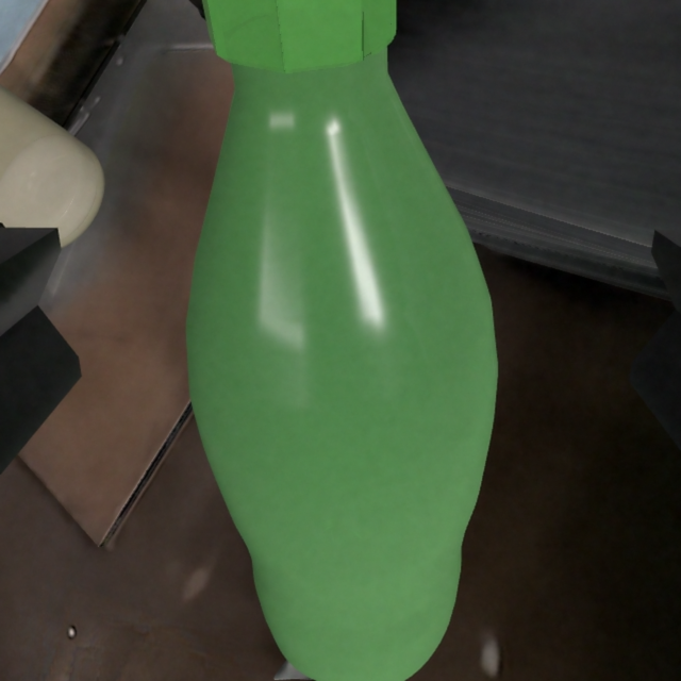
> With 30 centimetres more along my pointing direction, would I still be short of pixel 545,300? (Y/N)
N
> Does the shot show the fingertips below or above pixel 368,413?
above
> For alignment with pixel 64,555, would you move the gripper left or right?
left
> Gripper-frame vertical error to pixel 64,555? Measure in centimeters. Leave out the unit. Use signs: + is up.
-22.4
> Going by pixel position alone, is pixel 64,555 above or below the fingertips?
below
